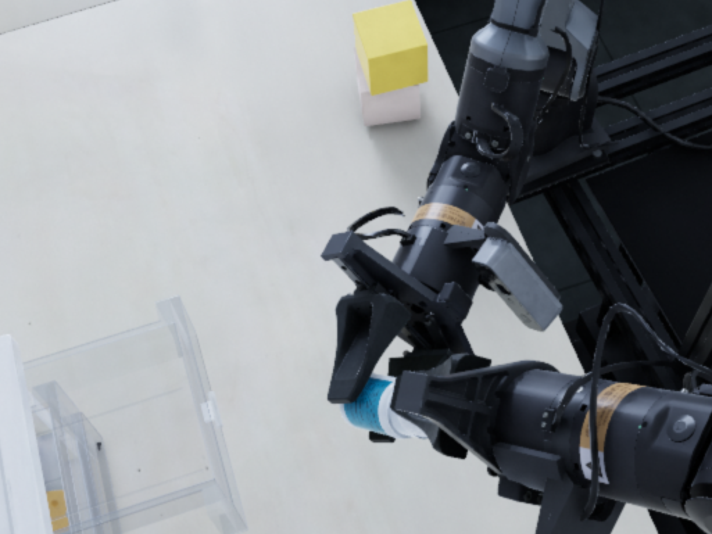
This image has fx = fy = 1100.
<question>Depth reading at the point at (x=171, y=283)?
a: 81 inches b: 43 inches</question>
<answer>b</answer>
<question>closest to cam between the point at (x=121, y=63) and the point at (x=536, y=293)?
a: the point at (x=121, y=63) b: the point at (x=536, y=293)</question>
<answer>b</answer>
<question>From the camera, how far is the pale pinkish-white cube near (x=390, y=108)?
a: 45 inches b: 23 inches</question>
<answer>a</answer>
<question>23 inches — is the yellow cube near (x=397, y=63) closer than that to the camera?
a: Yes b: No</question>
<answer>b</answer>
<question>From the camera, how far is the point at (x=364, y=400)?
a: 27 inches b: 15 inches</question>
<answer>a</answer>
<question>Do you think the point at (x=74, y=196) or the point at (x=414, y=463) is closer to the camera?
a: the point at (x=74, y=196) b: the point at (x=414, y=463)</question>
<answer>b</answer>
